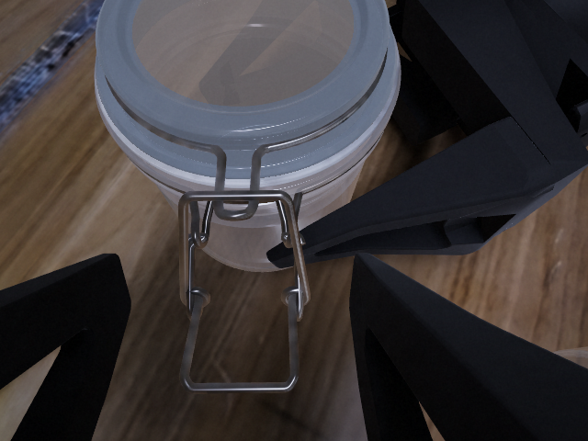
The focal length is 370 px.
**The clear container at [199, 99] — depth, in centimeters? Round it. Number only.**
8

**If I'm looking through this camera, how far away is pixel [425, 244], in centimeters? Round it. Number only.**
14

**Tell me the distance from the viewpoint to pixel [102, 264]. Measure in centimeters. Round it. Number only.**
7

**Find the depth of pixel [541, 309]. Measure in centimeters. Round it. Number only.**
15

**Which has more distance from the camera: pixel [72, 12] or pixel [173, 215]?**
pixel [72, 12]

